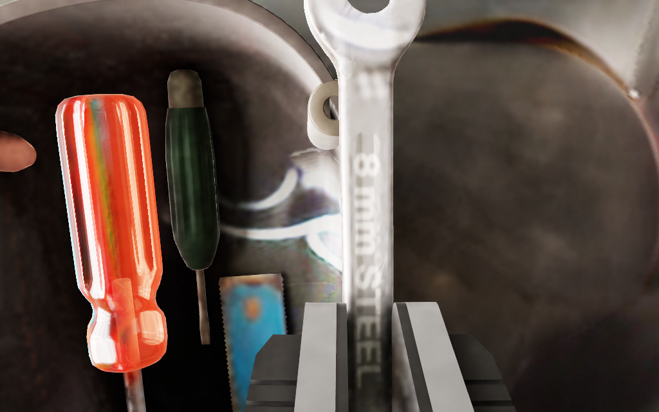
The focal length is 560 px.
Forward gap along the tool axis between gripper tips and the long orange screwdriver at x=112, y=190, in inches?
3.5 in
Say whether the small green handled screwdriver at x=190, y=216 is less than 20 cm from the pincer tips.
yes
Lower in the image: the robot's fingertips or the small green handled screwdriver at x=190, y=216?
the robot's fingertips
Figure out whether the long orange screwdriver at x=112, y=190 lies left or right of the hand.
left
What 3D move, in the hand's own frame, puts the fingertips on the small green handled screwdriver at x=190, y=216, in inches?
2.1 in to the left, 0.7 in down and 3.9 in forward
